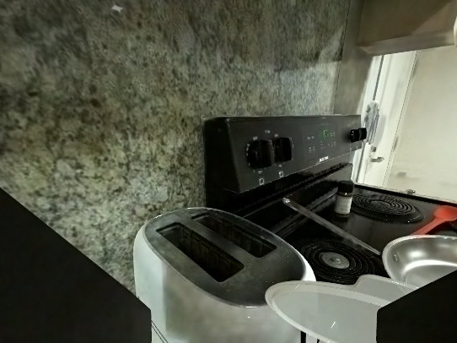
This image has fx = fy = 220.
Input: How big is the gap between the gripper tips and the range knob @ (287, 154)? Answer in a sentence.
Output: The range knob @ (287, 154) lies roughly 425 millimetres from the fingertips.
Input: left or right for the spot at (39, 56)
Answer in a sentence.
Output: With the gripper as reference, the spot at (39, 56) sits to the left.
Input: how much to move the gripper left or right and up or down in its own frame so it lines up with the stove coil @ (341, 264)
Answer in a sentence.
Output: Aligning the claw with the stove coil @ (341, 264) in the tool frame takes 205 millimetres right and 104 millimetres down.
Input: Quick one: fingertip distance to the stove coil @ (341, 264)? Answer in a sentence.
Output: The gap from the gripper tips to the stove coil @ (341, 264) is around 436 millimetres.
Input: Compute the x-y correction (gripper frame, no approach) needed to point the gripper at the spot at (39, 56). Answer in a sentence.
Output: The alignment correction needed for the spot at (39, 56) in the tool frame is 222 millimetres left and 190 millimetres up.
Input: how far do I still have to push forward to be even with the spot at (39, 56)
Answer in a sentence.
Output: Along where the gripper points, the separation between its tips and the spot at (39, 56) is 179 millimetres.
